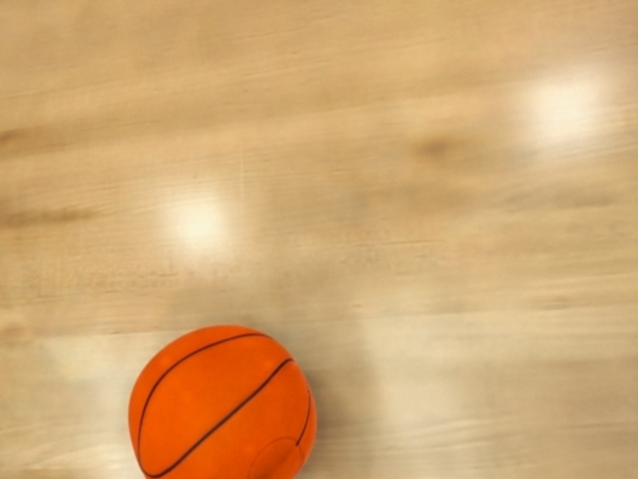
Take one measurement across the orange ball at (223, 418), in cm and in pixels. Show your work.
Physical size ≈ 8.3 cm
Opposite edges: (133, 449), (310, 390)
Size in pixels = √((310 − 133)² + (449 − 390)²) = 187 px
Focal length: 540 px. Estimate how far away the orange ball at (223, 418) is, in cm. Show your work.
Distance from the camera = focal length × physical size ÷ size in pixels = 540 × 8.3 ÷ 187 = 24.0 cm
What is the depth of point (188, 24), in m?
0.381
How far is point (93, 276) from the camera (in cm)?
34.9
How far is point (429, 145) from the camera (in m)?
0.314
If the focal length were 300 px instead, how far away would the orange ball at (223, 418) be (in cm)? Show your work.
Distance from the camera = focal length × physical size ÷ size in pixels = 300 × 8.3 ÷ 187 = 13.3 cm
